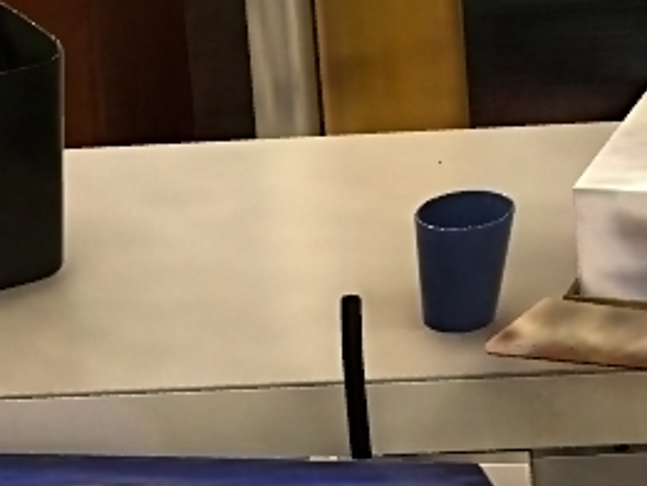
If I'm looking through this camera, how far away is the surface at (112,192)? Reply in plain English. The scene depth at the surface at (112,192) is 3.83 m.
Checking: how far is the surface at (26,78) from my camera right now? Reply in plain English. The distance from the camera to the surface at (26,78) is 3.60 m.
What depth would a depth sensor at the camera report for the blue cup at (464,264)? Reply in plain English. Seen from the camera, the blue cup at (464,264) lies at a depth of 3.50 m.
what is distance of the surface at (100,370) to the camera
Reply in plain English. Relative to the camera, the surface at (100,370) sits at a depth of 3.52 m.
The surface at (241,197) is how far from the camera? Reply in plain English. The surface at (241,197) sits 3.80 m from the camera.
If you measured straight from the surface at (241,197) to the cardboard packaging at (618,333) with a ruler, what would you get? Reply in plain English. The real-world distance between the surface at (241,197) and the cardboard packaging at (618,333) is approximately 0.47 m.
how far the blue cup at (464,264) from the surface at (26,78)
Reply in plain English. The estimated distance from the surface at (26,78) to the blue cup at (464,264) is 0.34 m.
